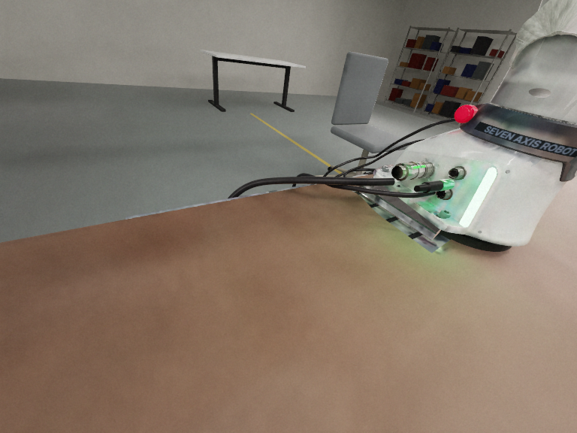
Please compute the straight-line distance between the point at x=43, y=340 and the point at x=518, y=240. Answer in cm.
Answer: around 47.5 centimeters
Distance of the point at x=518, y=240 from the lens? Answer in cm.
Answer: around 29.2 centimeters
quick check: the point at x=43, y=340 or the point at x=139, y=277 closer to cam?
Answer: the point at x=43, y=340
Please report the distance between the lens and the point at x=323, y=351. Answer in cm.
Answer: around 18.2 centimeters
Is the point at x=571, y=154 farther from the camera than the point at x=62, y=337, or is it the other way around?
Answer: the point at x=571, y=154
